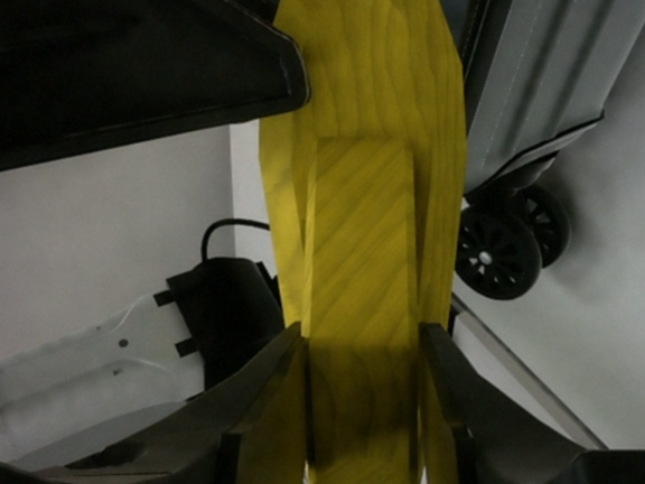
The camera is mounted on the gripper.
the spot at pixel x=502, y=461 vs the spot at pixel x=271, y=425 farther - The spot at pixel x=271, y=425
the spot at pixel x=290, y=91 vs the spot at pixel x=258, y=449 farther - The spot at pixel x=290, y=91
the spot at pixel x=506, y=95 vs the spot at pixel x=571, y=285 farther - The spot at pixel x=571, y=285
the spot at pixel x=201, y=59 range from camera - 13.0 cm
